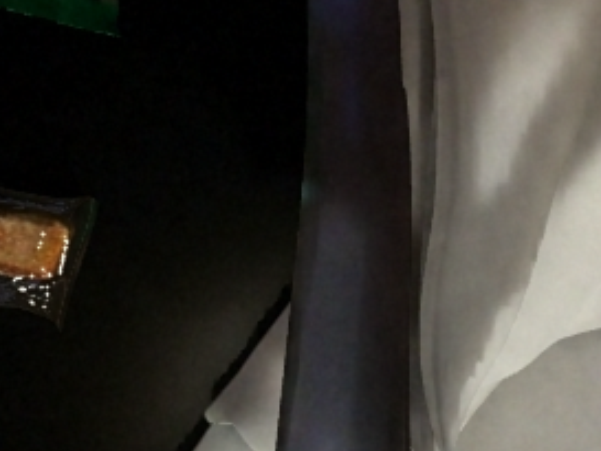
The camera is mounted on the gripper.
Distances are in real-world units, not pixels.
The spot at pixel (x=366, y=111) from the spot at pixel (x=75, y=322), distance? Tell me briefly.
Answer:
~15.1 cm
What depth does the camera see the spot at pixel (x=359, y=168) at? Tell me briefly.
Answer:
Close to 6.4 cm.
Guess how far the spot at pixel (x=241, y=205) is from the lens. Tell me briefly.
Answer:
I'd say 17.6 cm.
